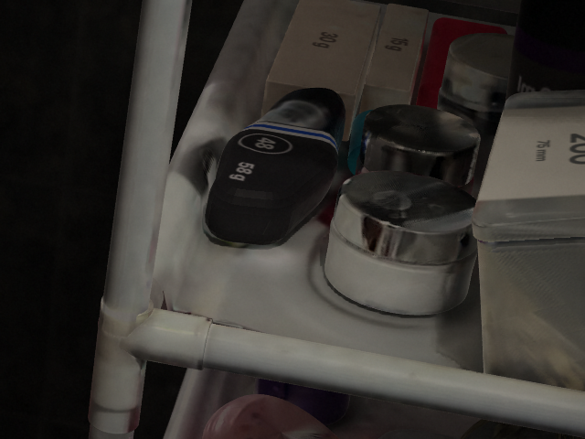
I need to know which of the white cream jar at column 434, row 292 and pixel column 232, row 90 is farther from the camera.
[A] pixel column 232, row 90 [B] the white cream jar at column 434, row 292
[A] pixel column 232, row 90
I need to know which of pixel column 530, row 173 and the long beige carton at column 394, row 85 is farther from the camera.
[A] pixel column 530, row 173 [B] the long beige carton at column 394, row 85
[B] the long beige carton at column 394, row 85
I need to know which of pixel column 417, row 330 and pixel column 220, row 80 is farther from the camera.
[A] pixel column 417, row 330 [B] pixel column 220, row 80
[B] pixel column 220, row 80
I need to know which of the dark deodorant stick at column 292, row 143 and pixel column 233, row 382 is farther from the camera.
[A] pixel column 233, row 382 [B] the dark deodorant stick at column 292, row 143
[A] pixel column 233, row 382
